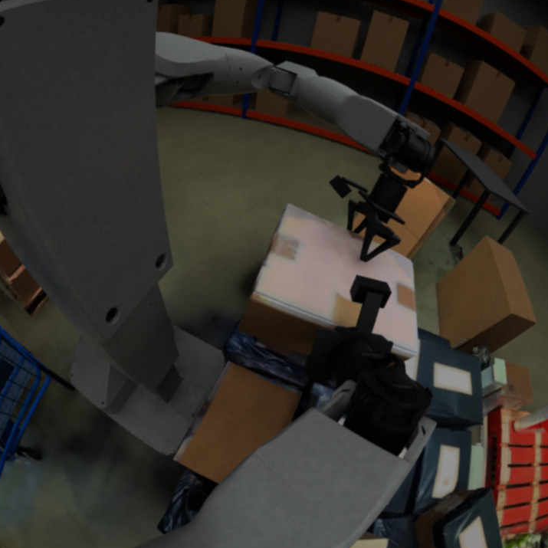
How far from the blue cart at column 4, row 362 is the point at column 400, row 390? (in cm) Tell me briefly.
roughly 80.1 centimeters

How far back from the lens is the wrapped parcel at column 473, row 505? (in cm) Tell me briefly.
41.0 centimeters or so.

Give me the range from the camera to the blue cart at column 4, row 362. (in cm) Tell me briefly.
39.4 centimeters from the camera.

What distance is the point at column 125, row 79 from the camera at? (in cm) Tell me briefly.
Roughly 18.6 centimeters from the viewpoint.

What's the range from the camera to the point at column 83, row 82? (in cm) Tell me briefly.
14.7 centimeters, roughly.

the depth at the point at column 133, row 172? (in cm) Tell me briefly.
About 26.9 centimeters.

